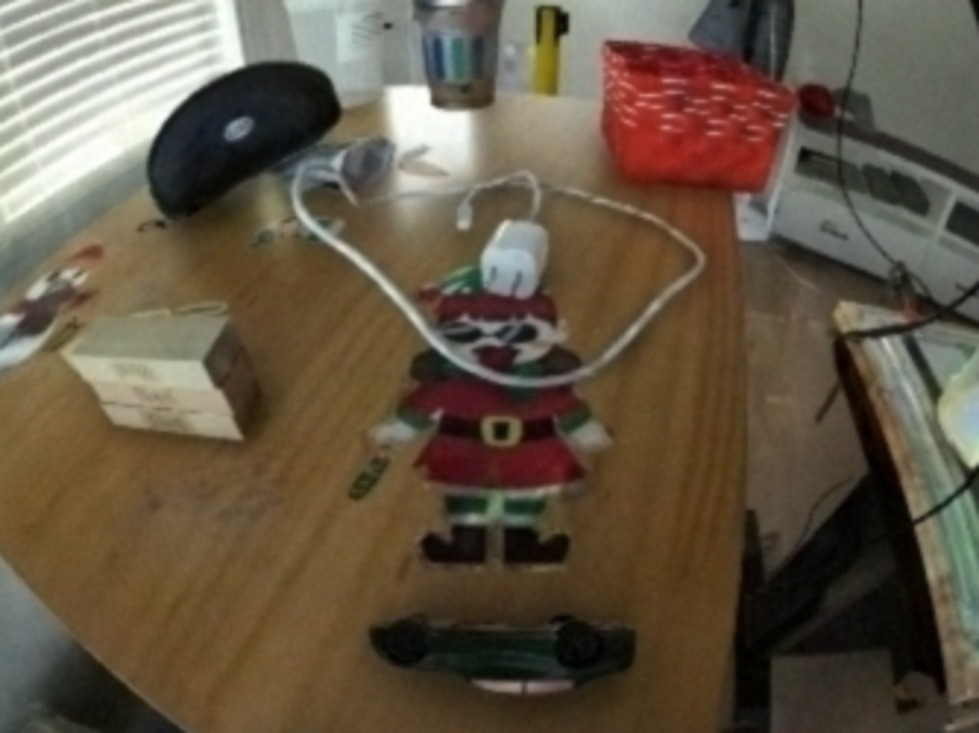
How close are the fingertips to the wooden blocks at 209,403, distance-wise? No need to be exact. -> about 6 in
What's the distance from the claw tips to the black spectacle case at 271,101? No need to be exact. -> about 15 in
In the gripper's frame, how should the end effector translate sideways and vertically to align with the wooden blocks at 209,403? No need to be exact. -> left: 5 in and up: 2 in
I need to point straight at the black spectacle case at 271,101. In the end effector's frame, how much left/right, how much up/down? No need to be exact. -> left: 7 in and up: 9 in
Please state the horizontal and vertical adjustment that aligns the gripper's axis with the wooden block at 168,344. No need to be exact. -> left: 5 in and up: 3 in
